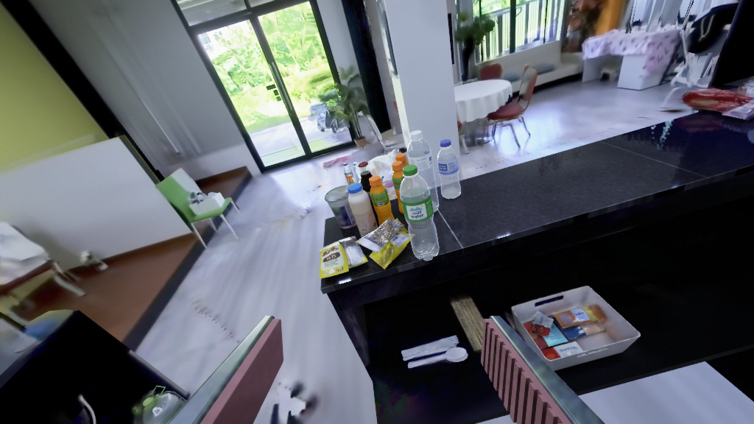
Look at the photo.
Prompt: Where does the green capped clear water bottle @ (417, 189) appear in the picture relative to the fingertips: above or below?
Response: above

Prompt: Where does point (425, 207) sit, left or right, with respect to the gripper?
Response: right

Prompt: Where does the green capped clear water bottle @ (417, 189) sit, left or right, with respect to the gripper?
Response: right

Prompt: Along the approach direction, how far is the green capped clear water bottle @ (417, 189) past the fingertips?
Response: around 420 mm

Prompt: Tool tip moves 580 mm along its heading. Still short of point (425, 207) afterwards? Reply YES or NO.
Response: NO

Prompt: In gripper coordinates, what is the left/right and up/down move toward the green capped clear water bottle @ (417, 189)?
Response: right by 78 mm / up by 29 mm

